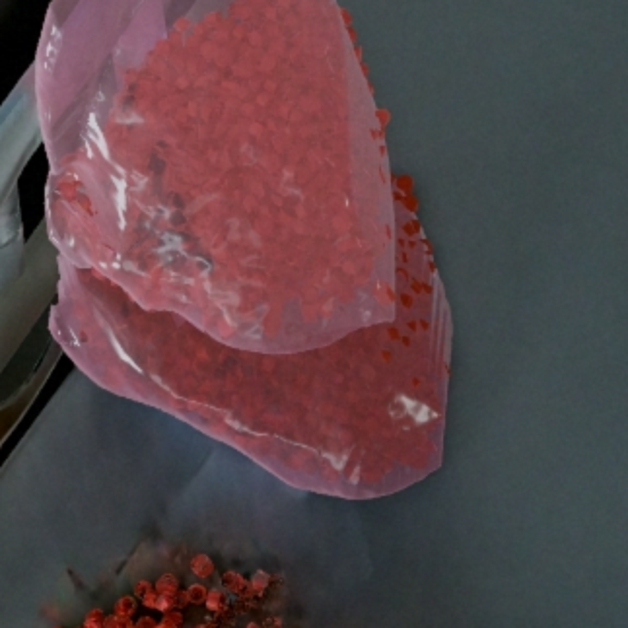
> The point at [37, 6]: more than 10 m from the lens or not?
no
> The point at [16, 67]: more than 2 m from the lens or not?
yes
> The point at [45, 279]: more than 3 m from the lens or not?
yes
> The point at [397, 269]: more than 2 m from the lens or not?
yes
